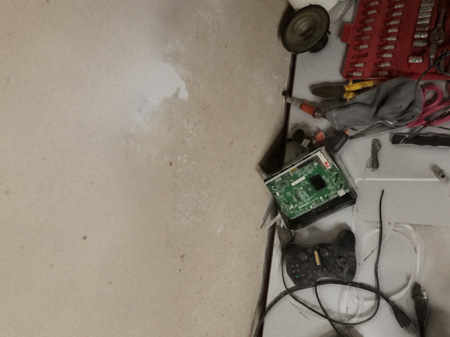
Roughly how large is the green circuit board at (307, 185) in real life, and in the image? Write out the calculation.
True span ≈ 15.5 cm
Opposite edges: (279, 202), (337, 169)
Span in pixels = sqrt((337 - 279)^2 + (202 - 169)^2) = 67 px
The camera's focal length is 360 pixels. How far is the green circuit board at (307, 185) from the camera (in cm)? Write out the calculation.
Depth = focal length * true span / span in pixels = 360 * 15.5 / 67 = 83.3 cm
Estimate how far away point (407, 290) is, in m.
0.64
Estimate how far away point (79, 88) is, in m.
0.57
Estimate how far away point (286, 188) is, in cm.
80.5
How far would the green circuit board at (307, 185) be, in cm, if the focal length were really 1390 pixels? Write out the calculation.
Depth = focal length * true span / span in pixels = 1390 * 15.5 / 67 = 321.6 cm
